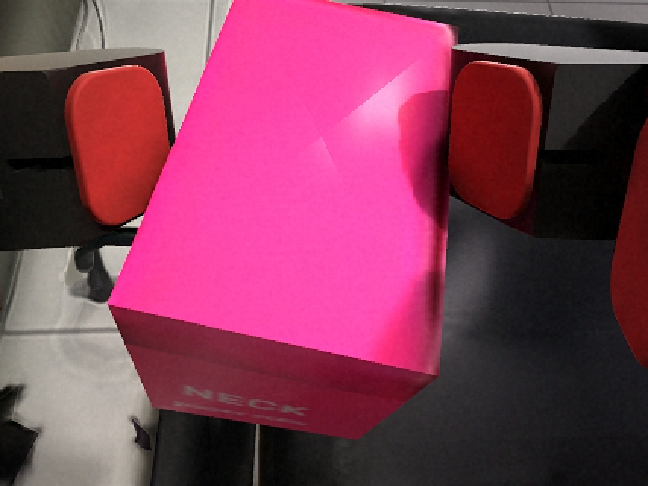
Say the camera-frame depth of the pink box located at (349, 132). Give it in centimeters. 15.5 centimetres
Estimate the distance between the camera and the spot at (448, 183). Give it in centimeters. 15.1 centimetres
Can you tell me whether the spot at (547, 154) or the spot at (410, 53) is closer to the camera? the spot at (547, 154)
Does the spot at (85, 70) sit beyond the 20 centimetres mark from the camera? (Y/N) N
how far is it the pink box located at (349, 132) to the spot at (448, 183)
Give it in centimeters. 3.0 centimetres
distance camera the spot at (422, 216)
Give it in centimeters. 14.4 centimetres
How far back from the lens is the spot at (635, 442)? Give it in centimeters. 30.3 centimetres
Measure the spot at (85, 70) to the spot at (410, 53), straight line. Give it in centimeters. 9.7 centimetres
